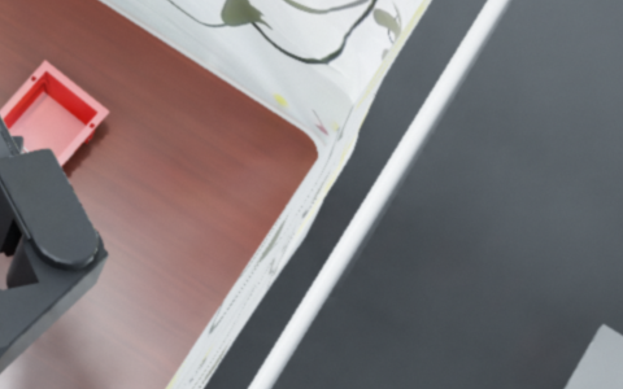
d_depth(pixel (x=386, y=349), pixel (x=13, y=169)) (metres):
1.19
estimated depth of pixel (x=448, y=252) (metres):
4.89
straight-line distance pixel (x=13, y=169) to pixel (x=238, y=365) (metres):
1.20
sensor-to-pixel (x=238, y=365) distance (metres):
4.78
pixel (x=493, y=8) → pixel (x=386, y=349) length (metres):
1.71
